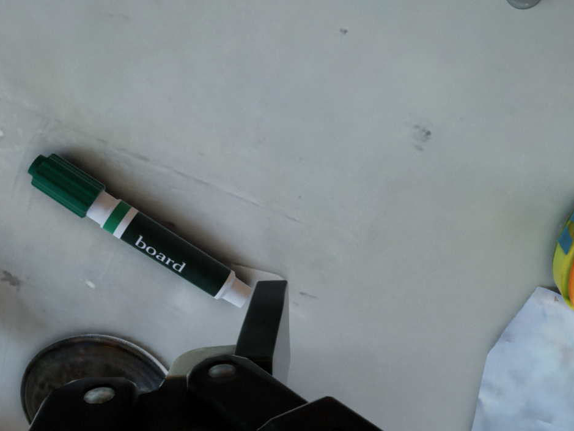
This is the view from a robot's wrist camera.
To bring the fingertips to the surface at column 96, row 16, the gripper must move 5.7 inches to the left, 2.5 inches up and 7.0 inches forward.
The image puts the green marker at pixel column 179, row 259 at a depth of 13.7 inches.
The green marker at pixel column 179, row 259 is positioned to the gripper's left.
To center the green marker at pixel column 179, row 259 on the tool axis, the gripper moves 4.5 inches to the left and 2.2 inches down.
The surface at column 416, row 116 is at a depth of 13.2 inches.
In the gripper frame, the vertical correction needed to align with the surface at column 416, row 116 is 0.6 inches up.
